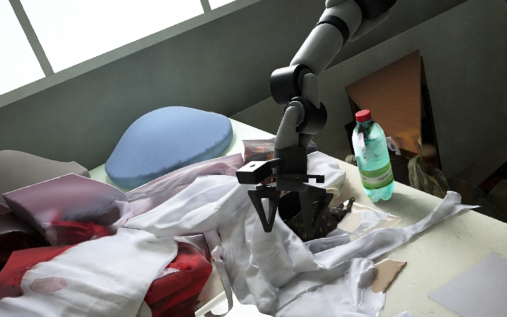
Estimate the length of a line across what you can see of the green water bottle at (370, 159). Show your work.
Real size ≈ 6.6 cm
Endpoints: (357, 163), (388, 156)
Apparent size = √((388 − 357)² + (163 − 156)²) = 32 px
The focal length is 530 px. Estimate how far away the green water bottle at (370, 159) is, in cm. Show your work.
Distance = focal length × real size / apparent size = 530 × 6.6 / 32 = 109.3 cm
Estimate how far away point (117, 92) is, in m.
1.861
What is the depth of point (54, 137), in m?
1.796
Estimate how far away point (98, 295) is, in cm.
91.1
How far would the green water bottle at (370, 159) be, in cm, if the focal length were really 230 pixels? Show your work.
Distance = focal length × real size / apparent size = 230 × 6.6 / 32 = 47.4 cm
